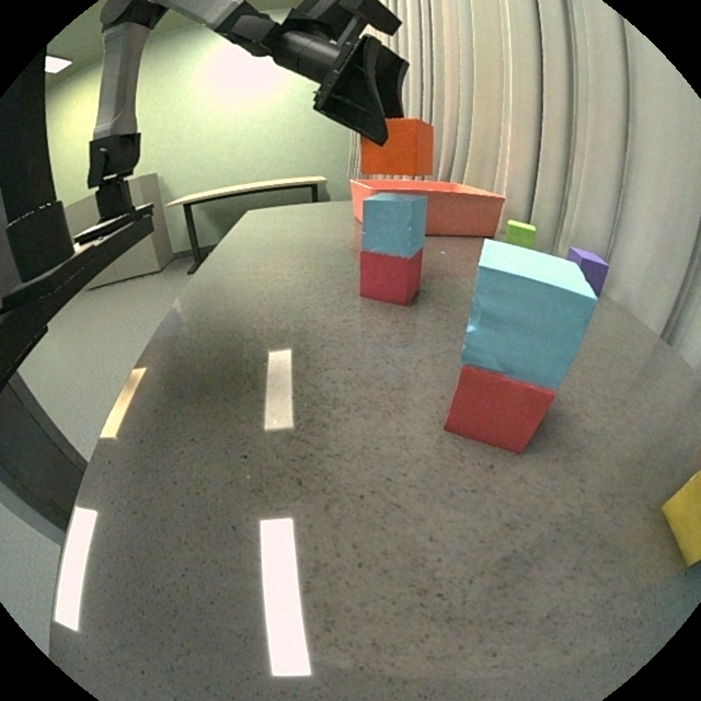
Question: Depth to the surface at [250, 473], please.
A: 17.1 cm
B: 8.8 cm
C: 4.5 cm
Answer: A: 17.1 cm

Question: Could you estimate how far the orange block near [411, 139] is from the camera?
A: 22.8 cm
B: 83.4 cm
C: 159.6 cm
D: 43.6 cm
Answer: A: 22.8 cm

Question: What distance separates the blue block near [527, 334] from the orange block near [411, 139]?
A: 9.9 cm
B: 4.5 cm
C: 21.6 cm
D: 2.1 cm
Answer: C: 21.6 cm

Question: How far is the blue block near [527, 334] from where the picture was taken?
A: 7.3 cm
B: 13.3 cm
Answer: B: 13.3 cm

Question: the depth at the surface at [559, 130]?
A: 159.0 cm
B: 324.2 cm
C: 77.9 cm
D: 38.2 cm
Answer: D: 38.2 cm

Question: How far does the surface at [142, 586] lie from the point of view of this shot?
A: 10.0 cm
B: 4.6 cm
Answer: A: 10.0 cm

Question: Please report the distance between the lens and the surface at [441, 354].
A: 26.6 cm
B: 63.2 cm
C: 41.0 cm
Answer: A: 26.6 cm

